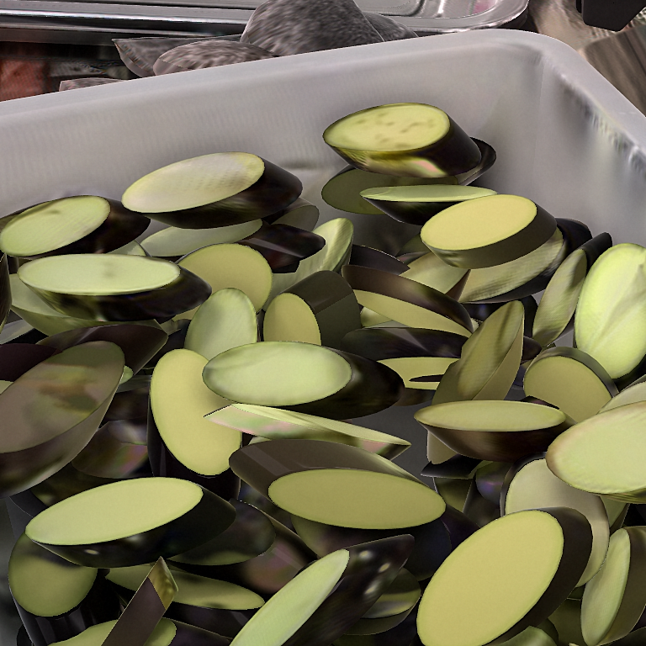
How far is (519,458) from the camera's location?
18.73 inches

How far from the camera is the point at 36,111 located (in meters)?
0.576

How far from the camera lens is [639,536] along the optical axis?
0.427 m

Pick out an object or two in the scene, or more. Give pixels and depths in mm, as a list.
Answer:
- eggplant slice (133, 277): 532 mm

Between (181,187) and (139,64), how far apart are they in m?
0.237

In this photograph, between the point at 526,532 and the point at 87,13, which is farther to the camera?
the point at 87,13

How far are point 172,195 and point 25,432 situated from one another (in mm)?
115

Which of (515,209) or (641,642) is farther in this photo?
(515,209)

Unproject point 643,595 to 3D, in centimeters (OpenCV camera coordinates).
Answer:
(7.2, 6.1, 41.4)

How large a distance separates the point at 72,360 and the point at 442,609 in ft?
0.427

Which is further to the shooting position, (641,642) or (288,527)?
(288,527)

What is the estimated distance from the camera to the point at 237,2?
84.0cm

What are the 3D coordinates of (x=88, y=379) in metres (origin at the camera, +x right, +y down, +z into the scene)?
(-0.062, 0.015, 0.487)

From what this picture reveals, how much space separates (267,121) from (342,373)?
0.393 ft

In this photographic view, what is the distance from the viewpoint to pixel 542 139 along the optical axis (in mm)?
604

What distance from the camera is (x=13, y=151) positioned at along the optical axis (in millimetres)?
578

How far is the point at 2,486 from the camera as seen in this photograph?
1.549 ft

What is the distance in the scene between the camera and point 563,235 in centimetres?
57.1
